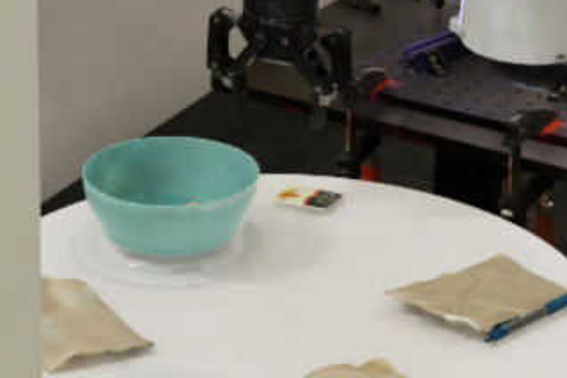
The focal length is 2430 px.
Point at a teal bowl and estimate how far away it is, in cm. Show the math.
Location: (117, 185)
Edges: (86, 196), (255, 196)
Size in pixels = 255 − 86 = 169 px
Physical size ≈ 16.0 cm
Depth = focal length × physical size ÷ size in pixels = 2430 × 16.0 ÷ 169 = 230.1 cm
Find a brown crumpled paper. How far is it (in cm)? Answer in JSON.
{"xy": [463, 300], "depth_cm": 228.1}
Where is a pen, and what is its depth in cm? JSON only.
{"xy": [520, 323], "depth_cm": 223.1}
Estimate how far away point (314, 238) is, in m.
2.405
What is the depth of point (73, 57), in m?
3.946
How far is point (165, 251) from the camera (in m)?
2.302
